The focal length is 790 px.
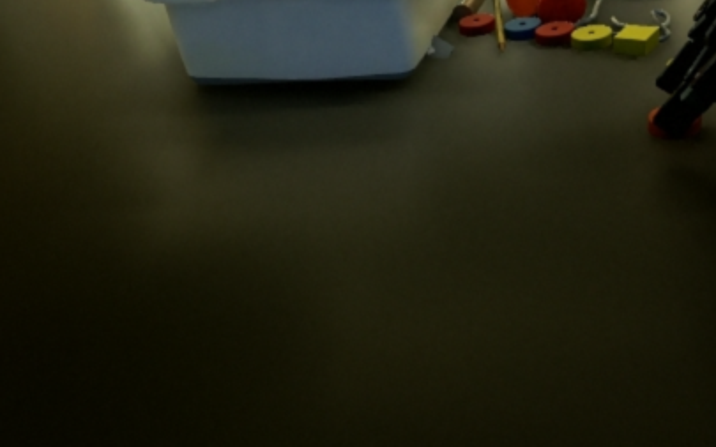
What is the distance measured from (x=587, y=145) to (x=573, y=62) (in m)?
0.150

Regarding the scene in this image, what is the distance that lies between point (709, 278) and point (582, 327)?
0.077m

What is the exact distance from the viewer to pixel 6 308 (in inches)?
20.24

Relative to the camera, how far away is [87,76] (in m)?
0.865

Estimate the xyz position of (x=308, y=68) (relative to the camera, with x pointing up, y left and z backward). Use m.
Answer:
(0.141, 0.044, -0.719)

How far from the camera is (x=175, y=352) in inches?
17.48

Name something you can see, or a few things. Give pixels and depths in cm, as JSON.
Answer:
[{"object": "white plastic bin", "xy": [289, 34], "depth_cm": 70.0}]

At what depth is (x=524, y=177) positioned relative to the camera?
20.81 inches

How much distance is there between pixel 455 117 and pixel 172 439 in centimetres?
34.5

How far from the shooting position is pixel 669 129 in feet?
1.655

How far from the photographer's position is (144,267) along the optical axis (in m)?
0.524

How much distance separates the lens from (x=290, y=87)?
2.419ft

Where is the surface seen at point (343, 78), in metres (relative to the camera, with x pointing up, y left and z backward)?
(0.132, 0.012, -0.717)

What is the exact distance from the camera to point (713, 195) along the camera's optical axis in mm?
470
